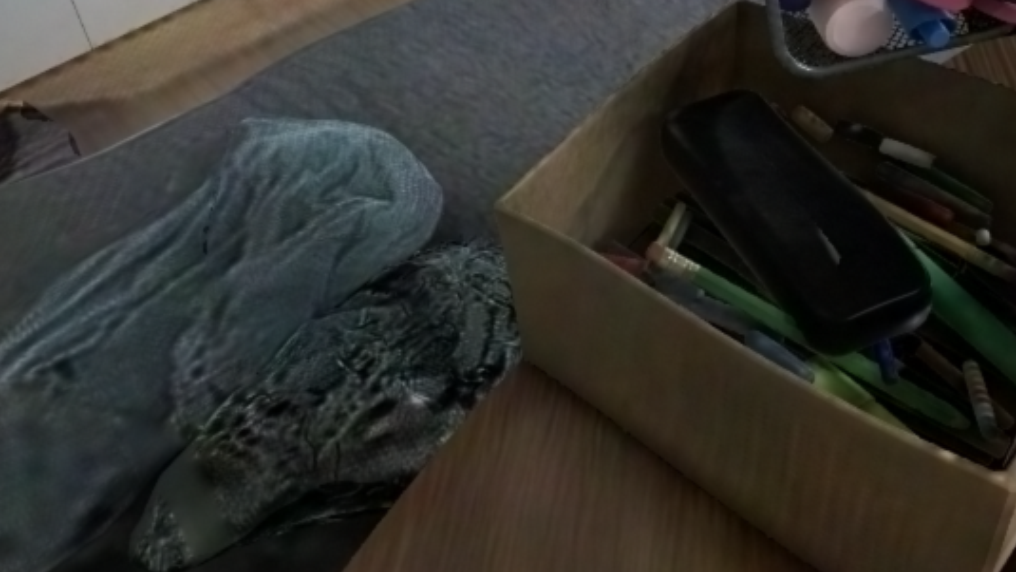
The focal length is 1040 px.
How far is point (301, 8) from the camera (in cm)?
236.5
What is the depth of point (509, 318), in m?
1.03
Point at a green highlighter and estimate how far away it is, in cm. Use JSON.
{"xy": [986, 343], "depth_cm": 45.2}
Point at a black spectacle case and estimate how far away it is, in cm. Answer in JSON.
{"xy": [857, 274], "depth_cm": 42.9}
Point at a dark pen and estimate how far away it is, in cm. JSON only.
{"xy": [973, 219], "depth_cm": 49.4}
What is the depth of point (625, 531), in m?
0.45
